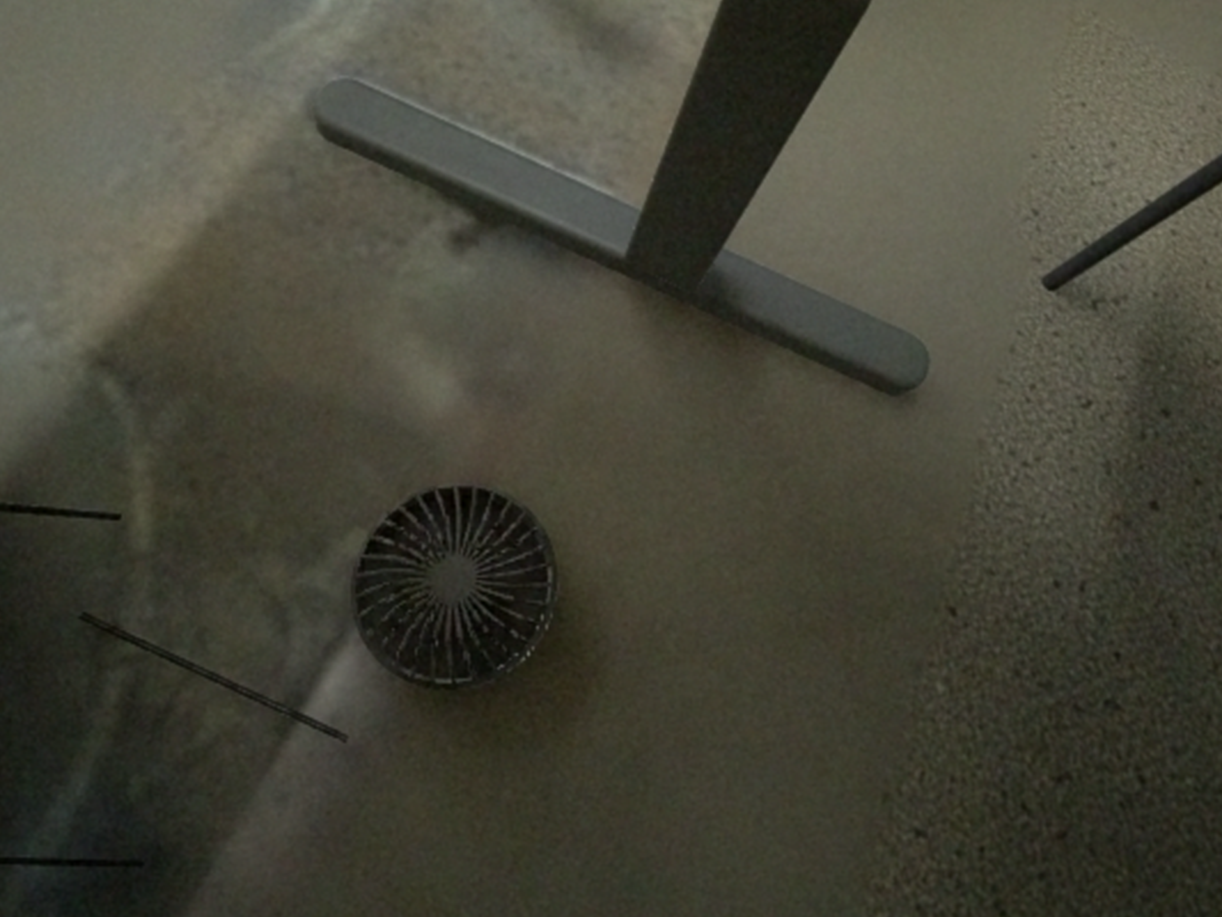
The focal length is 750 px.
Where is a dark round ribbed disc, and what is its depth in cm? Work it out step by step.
Position in the image: (434, 597)
Edges: (453, 481), (453, 689)
Size in pixels = 689 - 481 = 208 px
Real size ≈ 15.7 cm
Distance from the camera = focal length * real size / size in pixels = 750 * 15.7 / 208 = 56.6 cm
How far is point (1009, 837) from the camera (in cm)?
64.6
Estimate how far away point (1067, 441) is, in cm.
79.5
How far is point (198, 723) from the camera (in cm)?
56.4
